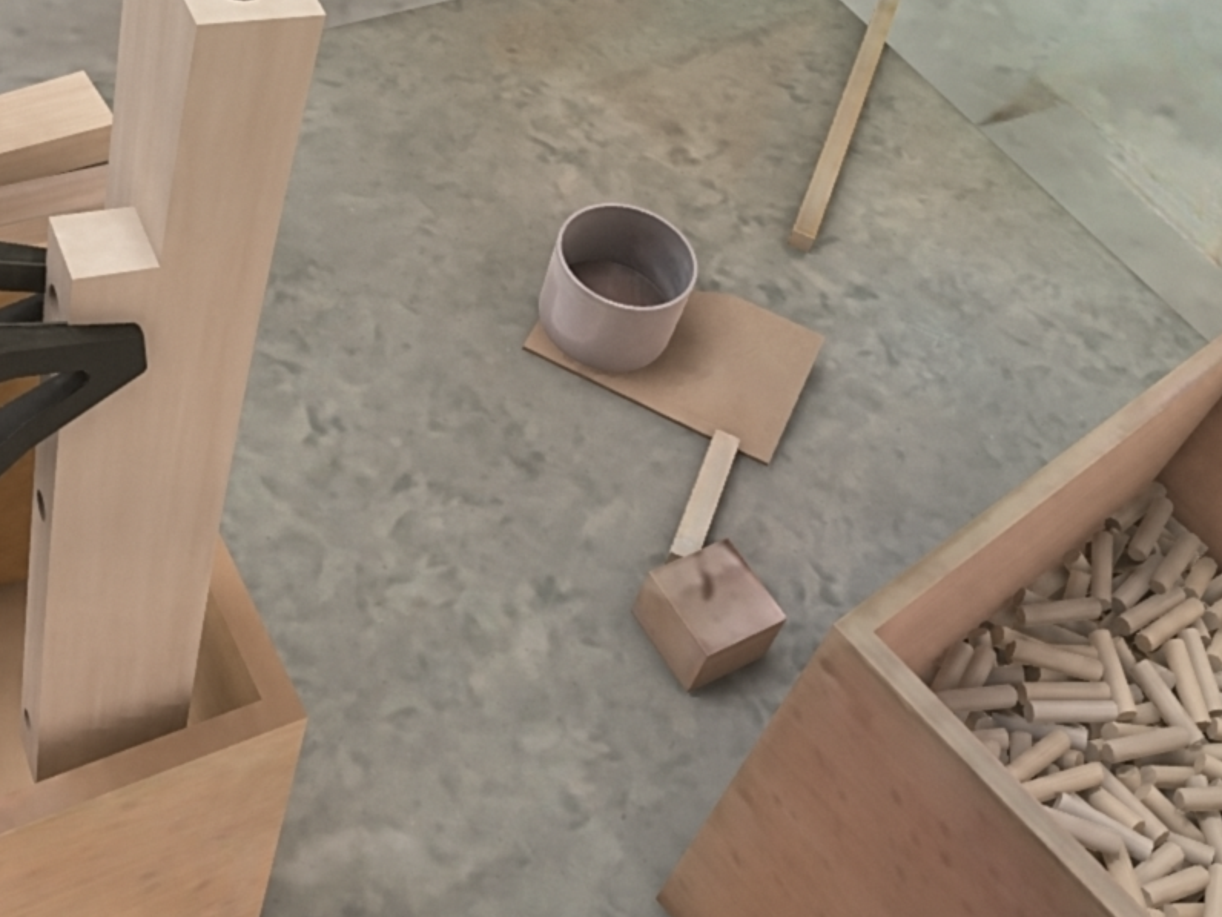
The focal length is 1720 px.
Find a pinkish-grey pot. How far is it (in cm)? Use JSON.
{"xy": [607, 288], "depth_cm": 99.3}
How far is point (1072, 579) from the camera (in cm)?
80.6
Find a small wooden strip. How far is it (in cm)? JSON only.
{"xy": [705, 499], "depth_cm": 90.9}
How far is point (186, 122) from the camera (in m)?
0.37
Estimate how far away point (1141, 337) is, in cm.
108.9
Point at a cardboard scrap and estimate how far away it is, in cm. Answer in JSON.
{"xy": [763, 355], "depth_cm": 98.2}
